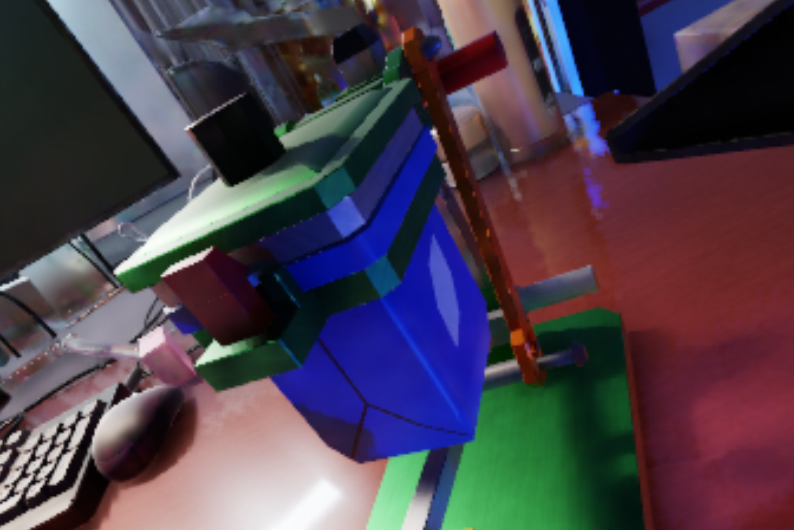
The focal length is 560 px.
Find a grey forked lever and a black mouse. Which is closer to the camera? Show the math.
Grey forked lever: pixel (435, 464), depth ≈ 17.6 cm
Black mouse: pixel (126, 455), depth ≈ 38.3 cm
Comparison: 17.6 < 38.3
Answer: grey forked lever
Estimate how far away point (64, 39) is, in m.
0.513
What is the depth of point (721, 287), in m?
0.276
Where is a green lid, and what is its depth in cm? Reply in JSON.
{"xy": [284, 173], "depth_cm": 11.4}
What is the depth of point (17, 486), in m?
0.401
